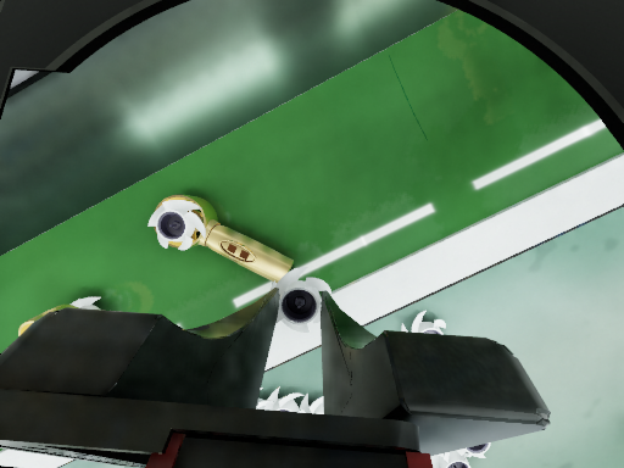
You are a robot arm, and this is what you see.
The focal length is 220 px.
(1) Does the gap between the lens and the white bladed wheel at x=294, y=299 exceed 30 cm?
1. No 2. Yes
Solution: 1.
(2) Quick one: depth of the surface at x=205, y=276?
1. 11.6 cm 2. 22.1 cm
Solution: 2.
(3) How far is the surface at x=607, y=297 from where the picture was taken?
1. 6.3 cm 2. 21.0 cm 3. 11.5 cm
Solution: 2.
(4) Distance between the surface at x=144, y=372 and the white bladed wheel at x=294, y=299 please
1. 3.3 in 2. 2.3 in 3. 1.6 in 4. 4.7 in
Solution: 4.
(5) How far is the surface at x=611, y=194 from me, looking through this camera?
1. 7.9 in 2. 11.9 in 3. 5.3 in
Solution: 1.
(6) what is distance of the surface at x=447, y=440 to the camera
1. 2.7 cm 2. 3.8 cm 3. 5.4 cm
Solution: 2.
